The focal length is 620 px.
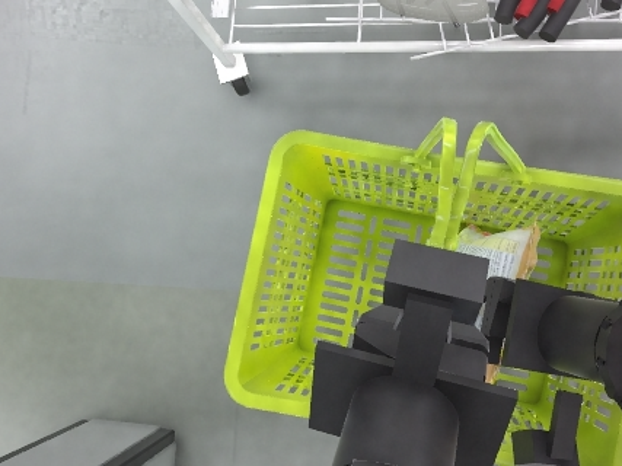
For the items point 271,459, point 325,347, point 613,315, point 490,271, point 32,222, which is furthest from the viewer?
point 32,222

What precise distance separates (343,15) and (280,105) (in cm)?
15.4

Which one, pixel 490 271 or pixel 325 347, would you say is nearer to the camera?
pixel 325 347

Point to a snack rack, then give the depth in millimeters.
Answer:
(225, 63), 812 millimeters

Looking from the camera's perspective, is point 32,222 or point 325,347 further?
point 32,222

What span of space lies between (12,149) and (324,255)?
54.3 cm

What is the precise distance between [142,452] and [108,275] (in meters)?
0.263

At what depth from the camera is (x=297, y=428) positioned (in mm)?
818

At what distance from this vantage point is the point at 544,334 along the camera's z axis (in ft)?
1.483

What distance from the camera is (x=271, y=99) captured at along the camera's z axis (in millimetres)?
874

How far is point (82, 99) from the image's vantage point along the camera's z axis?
930 millimetres

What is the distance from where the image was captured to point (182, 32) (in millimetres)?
911

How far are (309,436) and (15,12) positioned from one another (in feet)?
2.581

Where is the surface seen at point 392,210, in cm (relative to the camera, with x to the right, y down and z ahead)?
(9.5, -2.6, 72.2)

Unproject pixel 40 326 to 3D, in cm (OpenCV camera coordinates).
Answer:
(-39.8, 13.8, 90.3)

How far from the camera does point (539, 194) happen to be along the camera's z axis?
1.820 feet

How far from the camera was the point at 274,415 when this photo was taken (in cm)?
82.6

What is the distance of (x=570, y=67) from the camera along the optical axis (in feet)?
2.636
